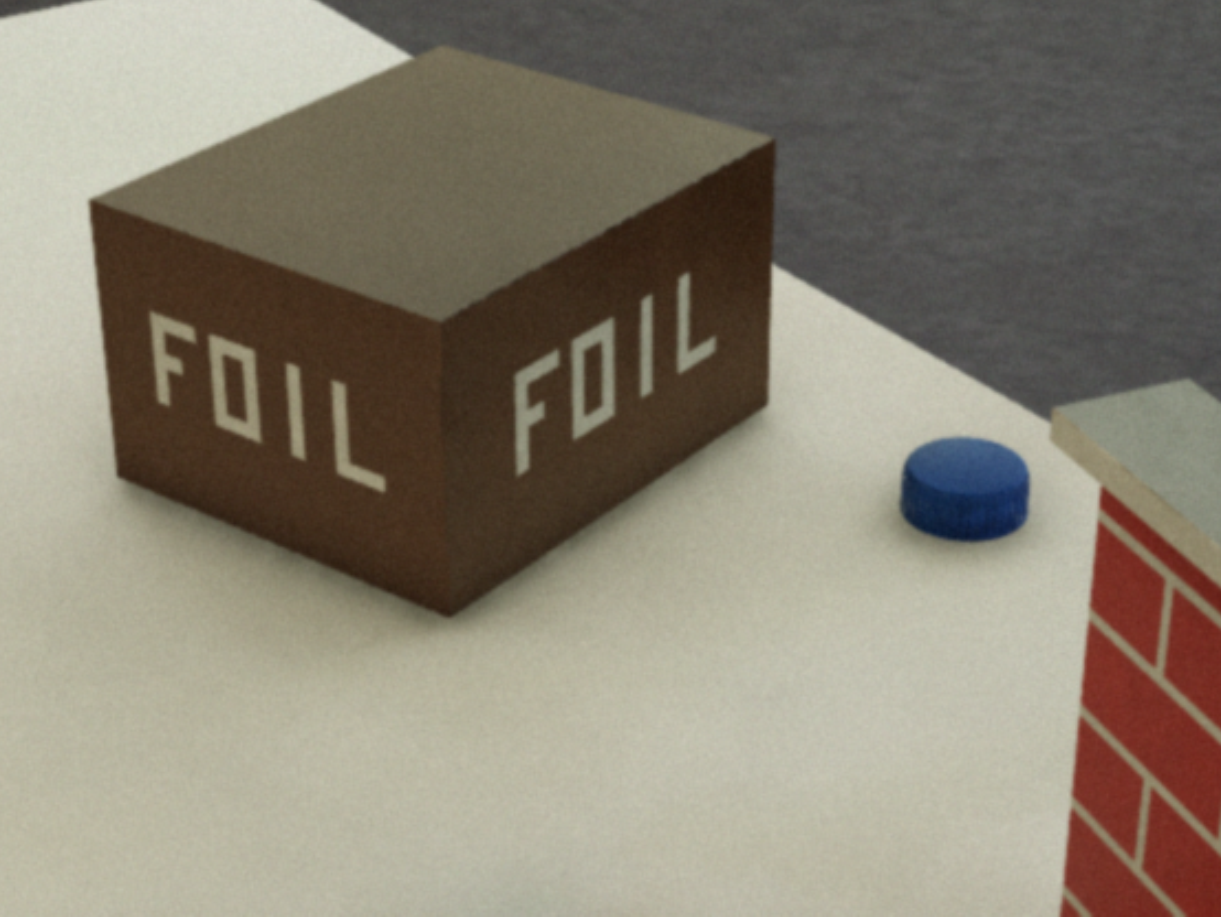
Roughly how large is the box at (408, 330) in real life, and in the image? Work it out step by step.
Actual span ≈ 16.6 cm
Endpoints: (101, 322), (768, 340)
Span in pixels = √((768 − 101)² + (340 − 322)²) = 667 px
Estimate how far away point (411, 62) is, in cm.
70.4
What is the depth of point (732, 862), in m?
0.527
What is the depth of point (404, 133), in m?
0.661
